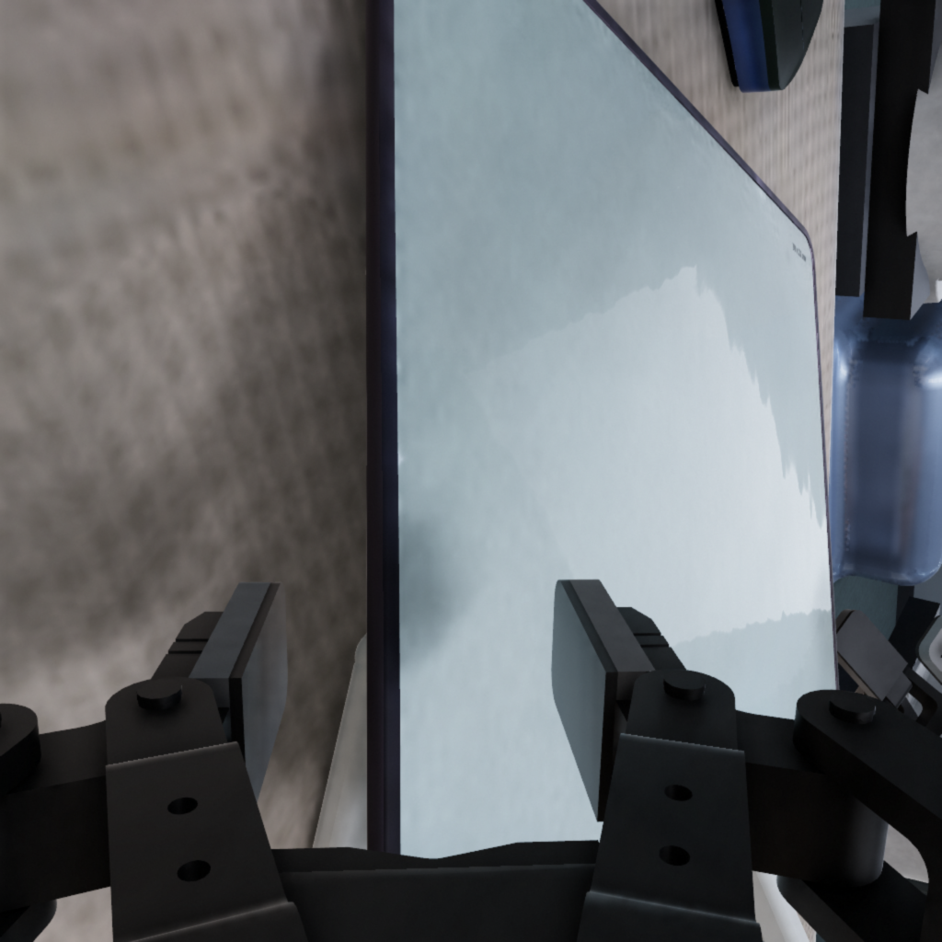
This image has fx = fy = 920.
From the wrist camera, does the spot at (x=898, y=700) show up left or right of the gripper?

right

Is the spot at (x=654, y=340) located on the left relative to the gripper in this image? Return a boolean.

false

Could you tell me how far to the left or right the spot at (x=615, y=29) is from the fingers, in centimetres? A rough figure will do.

right by 6 cm

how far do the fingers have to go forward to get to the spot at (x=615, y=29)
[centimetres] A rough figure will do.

13 cm

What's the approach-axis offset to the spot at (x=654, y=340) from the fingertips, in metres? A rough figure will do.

0.11 m

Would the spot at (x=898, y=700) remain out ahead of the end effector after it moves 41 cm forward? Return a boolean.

false

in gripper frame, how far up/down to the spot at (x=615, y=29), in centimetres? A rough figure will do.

up by 12 cm

